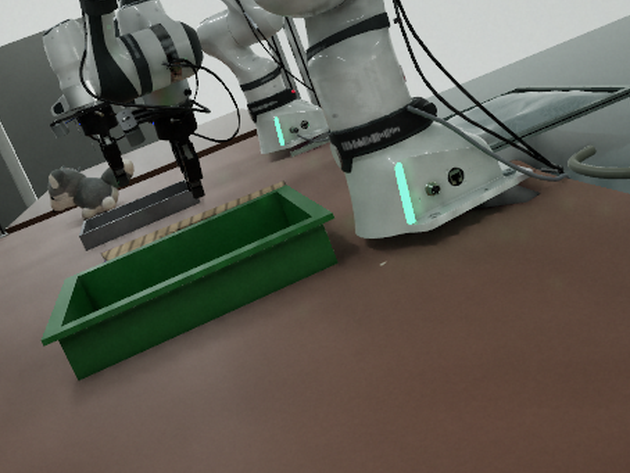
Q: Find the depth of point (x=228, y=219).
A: About 113.3 cm from the camera.
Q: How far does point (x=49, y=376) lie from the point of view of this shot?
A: Its depth is about 92.9 cm.
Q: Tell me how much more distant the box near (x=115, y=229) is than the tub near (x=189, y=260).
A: 53.8 cm, approximately.
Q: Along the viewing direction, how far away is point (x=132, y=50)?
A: Looks like 108.5 cm.
